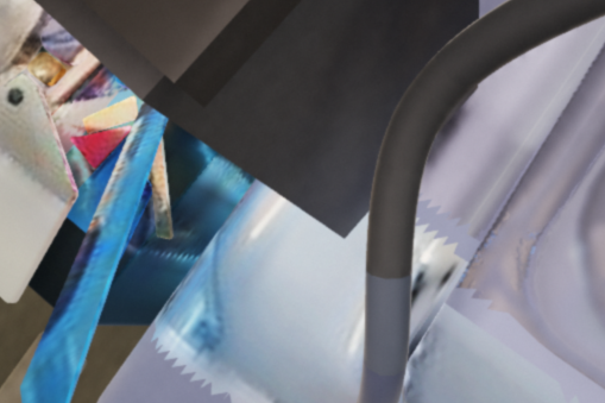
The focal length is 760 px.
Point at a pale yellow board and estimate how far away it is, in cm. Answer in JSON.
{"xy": [127, 114], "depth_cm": 66.9}
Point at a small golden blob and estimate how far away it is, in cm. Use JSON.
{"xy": [42, 62], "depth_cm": 66.5}
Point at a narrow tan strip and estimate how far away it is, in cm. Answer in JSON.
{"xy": [164, 214], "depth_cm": 63.8}
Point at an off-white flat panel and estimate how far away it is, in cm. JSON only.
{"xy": [16, 194], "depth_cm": 63.9}
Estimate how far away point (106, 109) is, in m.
0.674
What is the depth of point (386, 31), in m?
0.312
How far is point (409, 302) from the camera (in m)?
0.247
